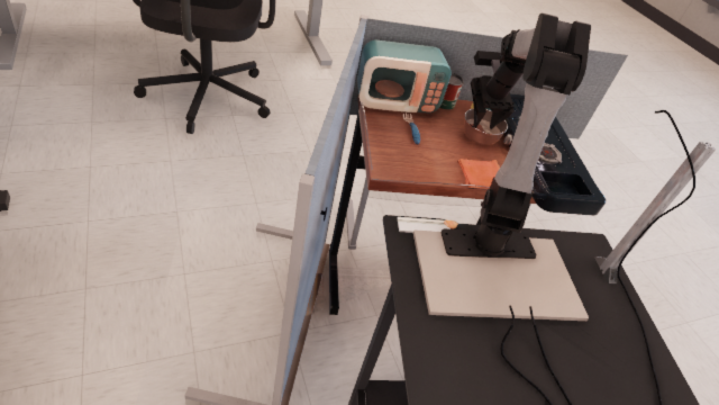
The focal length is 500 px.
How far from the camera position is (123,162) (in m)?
2.071

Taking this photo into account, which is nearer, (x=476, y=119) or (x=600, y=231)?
(x=476, y=119)

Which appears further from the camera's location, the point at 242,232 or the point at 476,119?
the point at 242,232

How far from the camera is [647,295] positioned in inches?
80.73

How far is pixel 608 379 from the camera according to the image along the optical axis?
88.7cm

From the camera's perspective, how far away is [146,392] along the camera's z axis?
1.429m

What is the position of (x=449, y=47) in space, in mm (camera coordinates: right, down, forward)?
(249, -425, 1377)

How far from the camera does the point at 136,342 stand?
1.529 m

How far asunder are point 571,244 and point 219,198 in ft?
4.516

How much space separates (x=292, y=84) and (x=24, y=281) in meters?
1.594

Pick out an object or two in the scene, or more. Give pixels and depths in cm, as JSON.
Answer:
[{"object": "orange cloth", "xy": [478, 171], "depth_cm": 123.2}]

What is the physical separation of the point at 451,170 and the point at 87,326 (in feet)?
3.924

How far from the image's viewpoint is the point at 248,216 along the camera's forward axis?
197.8 centimetres

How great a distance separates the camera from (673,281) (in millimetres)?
2134

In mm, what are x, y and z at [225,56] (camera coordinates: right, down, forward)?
(-752, -815, 2807)

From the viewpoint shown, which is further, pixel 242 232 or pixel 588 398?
pixel 242 232

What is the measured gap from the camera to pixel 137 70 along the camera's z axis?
8.413 ft

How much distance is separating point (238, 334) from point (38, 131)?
1313 mm
